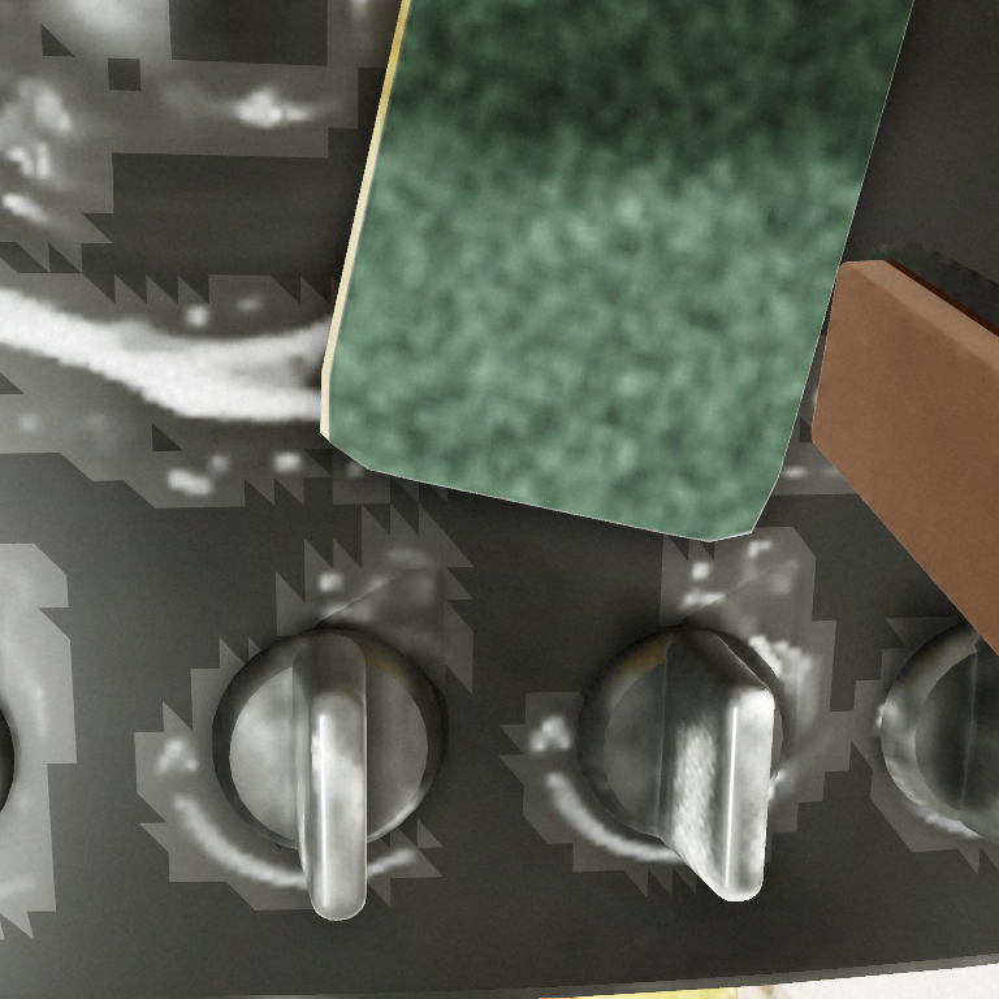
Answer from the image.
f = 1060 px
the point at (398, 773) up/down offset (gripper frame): down: 0.10 m
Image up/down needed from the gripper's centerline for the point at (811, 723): down
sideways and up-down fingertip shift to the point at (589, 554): right: 0.04 m / down: 0.07 m
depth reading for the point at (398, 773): 0.19 m
